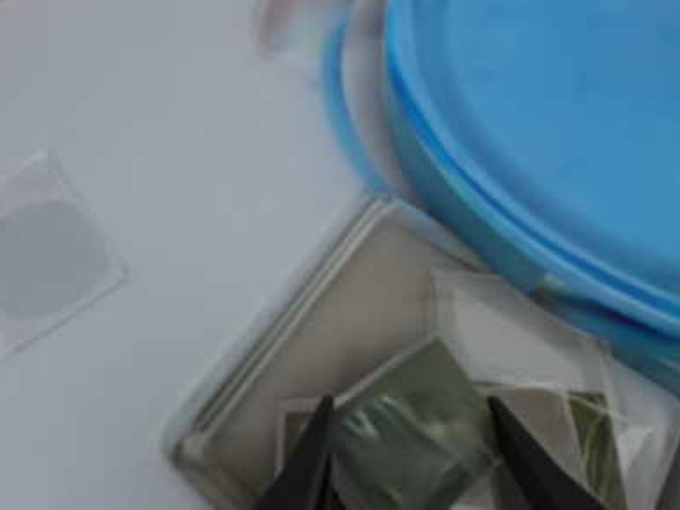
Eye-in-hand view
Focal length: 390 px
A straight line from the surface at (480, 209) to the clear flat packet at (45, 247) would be 8.1 inches long.
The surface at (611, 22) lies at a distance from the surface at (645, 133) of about 2.9 inches.
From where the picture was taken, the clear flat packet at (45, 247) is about 8.1 inches away.
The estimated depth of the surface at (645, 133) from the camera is 6.4 inches.
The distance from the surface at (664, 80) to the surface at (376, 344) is 7.3 inches.
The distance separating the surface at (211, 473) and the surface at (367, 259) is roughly 4.1 inches.
